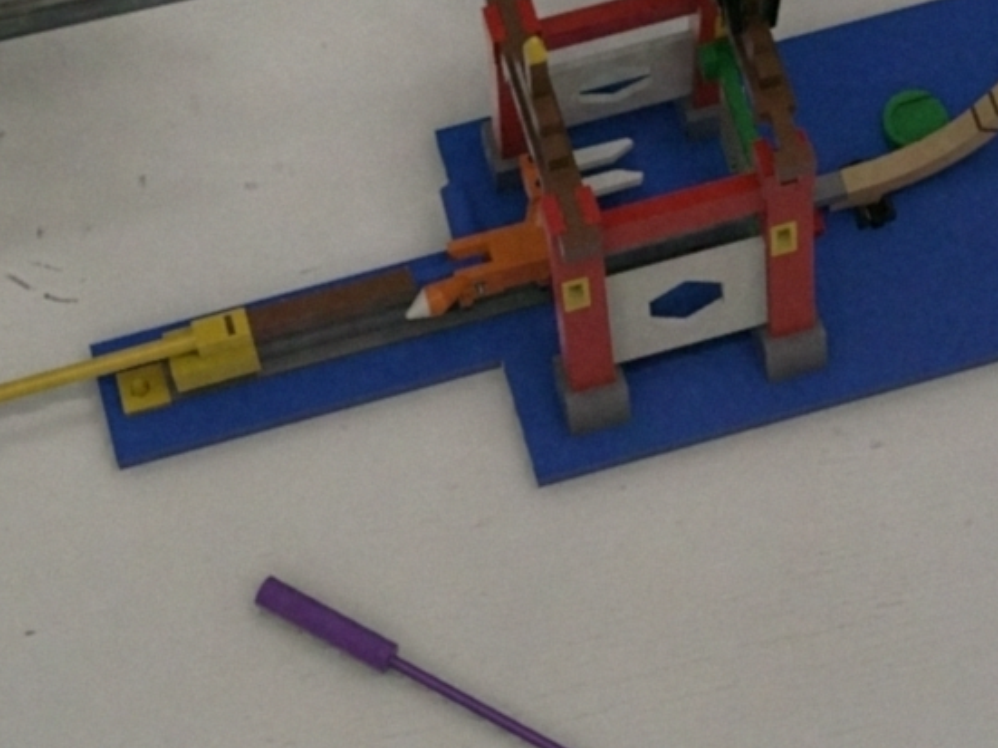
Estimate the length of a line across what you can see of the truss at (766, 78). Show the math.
True size ≈ 7.3 cm
Opposite edges: (746, 5), (795, 178)
Size in the image = √((795 - 746)² + (178 - 5)²) = 180 px
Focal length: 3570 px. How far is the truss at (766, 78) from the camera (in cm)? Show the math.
Depth = focal length × true size / size in the image = 3570 × 7.3 / 180 = 144.8 cm
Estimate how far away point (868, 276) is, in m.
1.638
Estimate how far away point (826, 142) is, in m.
1.672
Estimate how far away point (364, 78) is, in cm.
170.8
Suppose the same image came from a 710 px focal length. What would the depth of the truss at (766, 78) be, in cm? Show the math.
Depth = focal length × true size / size in the image = 710 × 7.3 / 180 = 28.8 cm
